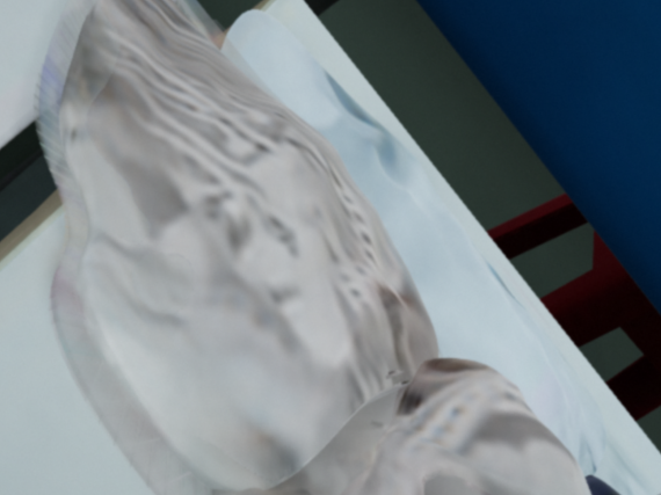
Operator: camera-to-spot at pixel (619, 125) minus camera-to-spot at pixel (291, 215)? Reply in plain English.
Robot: by 3.3 ft
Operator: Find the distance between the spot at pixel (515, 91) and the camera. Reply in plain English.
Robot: About 4.5 ft.
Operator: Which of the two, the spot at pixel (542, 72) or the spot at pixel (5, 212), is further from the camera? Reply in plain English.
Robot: I think the spot at pixel (542, 72).
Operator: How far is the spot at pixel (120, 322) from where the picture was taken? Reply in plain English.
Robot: I'd say 1.0 ft.
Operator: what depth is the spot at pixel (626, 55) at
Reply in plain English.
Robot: Estimated at 4.3 ft.
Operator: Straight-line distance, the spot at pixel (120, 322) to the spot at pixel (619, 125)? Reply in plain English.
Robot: That's roughly 3.6 ft.
